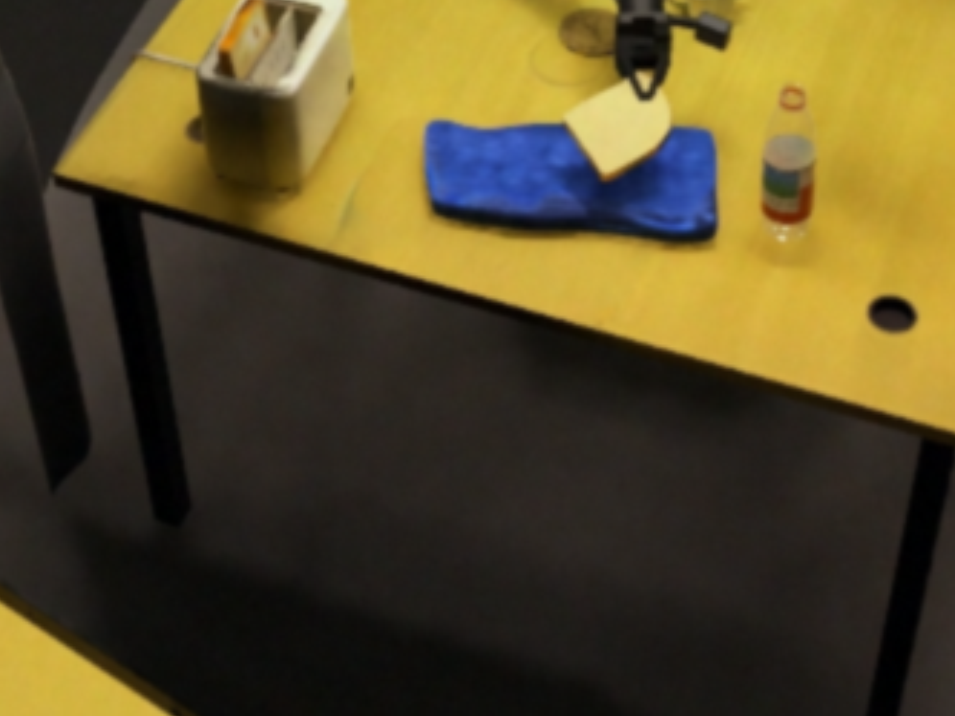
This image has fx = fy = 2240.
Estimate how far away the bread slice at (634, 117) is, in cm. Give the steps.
Physical size ≈ 12.2 cm
Opposite edges: (581, 150), (667, 99)
Size in pixels = √((667 - 581)² + (150 - 99)²) = 100 px
Depth = focal length × physical size / size in pixels = 2240 × 12.2 / 100 = 273.3 cm
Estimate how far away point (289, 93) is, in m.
2.63
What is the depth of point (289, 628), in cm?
315.1
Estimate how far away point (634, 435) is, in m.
3.41
